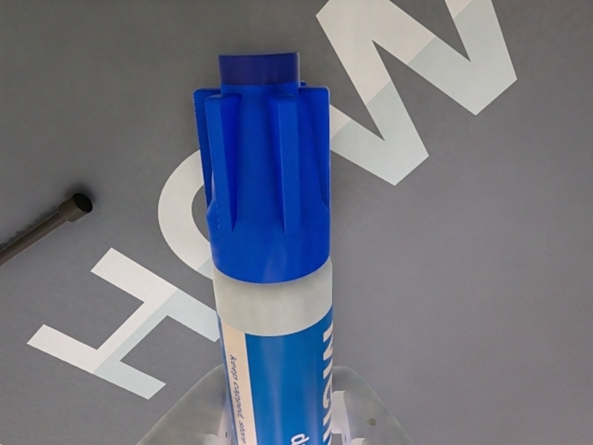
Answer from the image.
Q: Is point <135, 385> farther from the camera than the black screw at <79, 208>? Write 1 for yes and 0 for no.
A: 1
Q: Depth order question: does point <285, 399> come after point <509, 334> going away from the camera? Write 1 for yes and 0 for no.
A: 0
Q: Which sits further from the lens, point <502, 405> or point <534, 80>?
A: Point <502, 405>
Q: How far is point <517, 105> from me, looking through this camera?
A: 8.8 cm
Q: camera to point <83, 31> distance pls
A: 7.5 cm
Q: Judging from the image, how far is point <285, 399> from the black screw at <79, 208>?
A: 6.1 cm
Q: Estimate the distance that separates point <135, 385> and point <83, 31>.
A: 10.1 cm
